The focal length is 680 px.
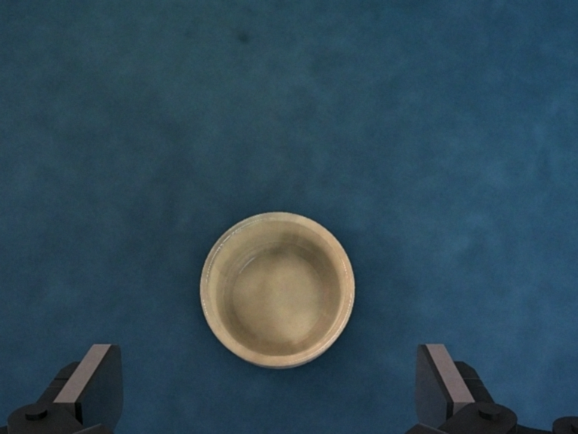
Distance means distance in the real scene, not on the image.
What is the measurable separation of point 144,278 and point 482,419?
0.588 feet

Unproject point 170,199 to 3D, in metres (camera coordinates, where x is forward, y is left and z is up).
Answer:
(0.302, 0.053, 0.008)

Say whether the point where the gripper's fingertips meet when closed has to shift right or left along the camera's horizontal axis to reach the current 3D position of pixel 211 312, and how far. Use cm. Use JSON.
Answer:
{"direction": "left", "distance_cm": 2.3}

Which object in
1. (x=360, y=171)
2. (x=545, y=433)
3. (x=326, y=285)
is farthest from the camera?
(x=360, y=171)

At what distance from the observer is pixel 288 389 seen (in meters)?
0.283

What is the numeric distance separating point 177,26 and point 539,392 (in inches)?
9.03

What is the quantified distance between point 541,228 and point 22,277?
0.227 m

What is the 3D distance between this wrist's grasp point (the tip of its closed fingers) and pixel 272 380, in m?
0.084

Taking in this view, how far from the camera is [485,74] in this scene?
315 millimetres

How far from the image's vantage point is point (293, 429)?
279 millimetres

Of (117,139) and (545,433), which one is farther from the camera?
(117,139)

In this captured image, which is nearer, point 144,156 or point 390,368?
point 390,368

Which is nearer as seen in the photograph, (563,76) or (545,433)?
(545,433)

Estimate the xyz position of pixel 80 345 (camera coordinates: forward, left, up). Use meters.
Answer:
(0.287, 0.088, -0.054)

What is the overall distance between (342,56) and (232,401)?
0.163 m

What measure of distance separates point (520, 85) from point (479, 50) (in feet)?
0.082

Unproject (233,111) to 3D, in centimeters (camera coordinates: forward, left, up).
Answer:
(31.1, 2.5, 4.8)

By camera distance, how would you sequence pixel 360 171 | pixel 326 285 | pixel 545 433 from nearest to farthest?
pixel 545 433 < pixel 326 285 < pixel 360 171

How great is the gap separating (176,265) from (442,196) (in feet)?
0.397

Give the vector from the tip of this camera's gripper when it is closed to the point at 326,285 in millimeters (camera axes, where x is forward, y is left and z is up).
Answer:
(79, -21, 16)

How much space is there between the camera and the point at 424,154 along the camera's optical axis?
0.306 meters

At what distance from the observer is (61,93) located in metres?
0.313

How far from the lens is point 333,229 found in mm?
298

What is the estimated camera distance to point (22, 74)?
31.5cm

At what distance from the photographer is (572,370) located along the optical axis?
28.5 centimetres

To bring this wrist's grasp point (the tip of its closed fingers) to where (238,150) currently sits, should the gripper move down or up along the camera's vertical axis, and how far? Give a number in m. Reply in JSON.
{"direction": "up", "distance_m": 0.074}

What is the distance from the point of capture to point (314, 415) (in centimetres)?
28.0
